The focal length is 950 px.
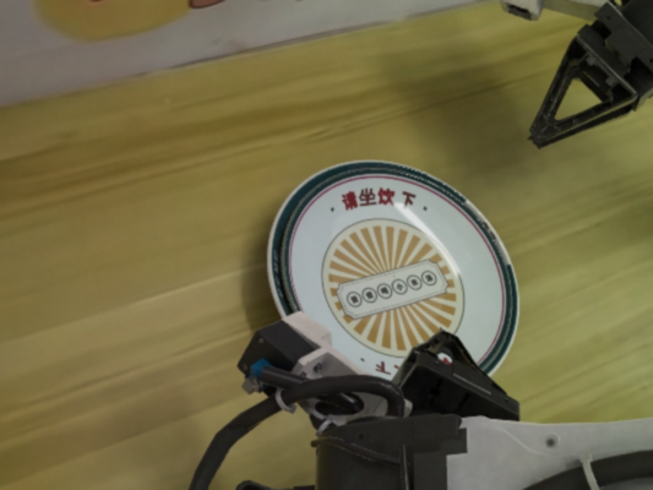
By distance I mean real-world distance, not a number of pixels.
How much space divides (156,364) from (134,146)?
18.5 cm

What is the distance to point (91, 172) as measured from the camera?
2.394 ft

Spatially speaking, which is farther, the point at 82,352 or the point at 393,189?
the point at 393,189

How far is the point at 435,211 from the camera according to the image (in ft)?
2.512

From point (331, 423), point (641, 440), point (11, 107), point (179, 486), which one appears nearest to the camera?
point (641, 440)

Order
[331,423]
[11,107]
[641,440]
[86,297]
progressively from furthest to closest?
[11,107] > [86,297] > [331,423] > [641,440]

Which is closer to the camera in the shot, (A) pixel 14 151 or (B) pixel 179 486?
(B) pixel 179 486

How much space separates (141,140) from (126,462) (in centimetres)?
26.2

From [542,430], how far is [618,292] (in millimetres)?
514

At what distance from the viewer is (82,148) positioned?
73.7 cm

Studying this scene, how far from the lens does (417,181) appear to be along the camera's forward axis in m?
0.762

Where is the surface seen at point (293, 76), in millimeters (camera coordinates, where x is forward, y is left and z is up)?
(839, 29, 149)

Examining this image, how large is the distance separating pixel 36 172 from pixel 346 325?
0.859 feet

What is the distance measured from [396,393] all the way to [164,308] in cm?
25.9

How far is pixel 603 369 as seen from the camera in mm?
796

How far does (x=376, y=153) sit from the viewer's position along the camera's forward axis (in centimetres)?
82.8

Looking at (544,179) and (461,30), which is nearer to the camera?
(544,179)

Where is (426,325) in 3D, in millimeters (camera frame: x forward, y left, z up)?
(725, -77, -61)

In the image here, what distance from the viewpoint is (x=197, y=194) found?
75.1 cm

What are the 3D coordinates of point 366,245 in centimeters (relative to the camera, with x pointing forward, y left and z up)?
(74.1, -3.2, 0.0)

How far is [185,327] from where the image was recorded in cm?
69.4

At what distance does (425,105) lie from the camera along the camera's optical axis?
87.2 centimetres

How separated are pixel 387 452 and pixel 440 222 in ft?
1.334
